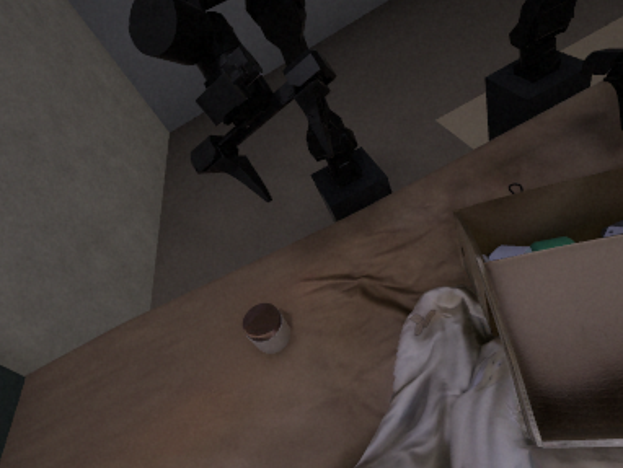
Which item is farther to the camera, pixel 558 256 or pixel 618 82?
pixel 618 82

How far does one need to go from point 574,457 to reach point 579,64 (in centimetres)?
82.4

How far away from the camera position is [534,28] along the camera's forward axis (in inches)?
30.76

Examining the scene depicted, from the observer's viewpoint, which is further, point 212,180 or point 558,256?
point 212,180

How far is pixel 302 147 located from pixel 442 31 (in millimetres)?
940

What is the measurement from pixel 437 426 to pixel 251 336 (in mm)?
302

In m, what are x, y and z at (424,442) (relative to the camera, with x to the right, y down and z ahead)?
(0.123, 0.231, 0.430)

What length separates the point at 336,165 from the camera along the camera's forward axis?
846 mm

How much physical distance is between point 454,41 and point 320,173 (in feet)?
4.639

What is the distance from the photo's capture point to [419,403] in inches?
18.69

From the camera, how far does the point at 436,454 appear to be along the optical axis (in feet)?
1.341

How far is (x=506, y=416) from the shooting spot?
377mm

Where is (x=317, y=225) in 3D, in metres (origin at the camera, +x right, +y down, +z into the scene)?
(0.013, -0.030, 1.486)

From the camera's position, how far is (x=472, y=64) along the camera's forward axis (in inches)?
69.73

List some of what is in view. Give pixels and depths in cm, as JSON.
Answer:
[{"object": "jar", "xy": [278, 346], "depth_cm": 63.9}]

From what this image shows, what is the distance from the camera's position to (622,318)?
378 mm

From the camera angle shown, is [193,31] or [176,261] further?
[176,261]

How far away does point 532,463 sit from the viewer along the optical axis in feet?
1.063
